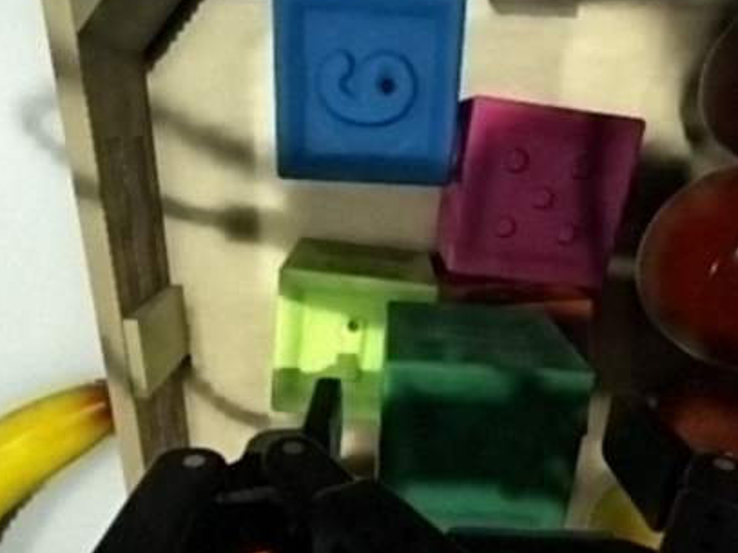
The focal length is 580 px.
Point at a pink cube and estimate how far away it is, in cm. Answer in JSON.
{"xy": [564, 209], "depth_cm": 18.7}
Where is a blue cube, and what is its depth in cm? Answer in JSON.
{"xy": [330, 62], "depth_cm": 16.8}
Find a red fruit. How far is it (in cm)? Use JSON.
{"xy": [733, 229], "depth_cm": 18.4}
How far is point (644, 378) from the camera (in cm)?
26.4
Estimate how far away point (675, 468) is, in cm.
13.1
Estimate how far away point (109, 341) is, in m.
0.201
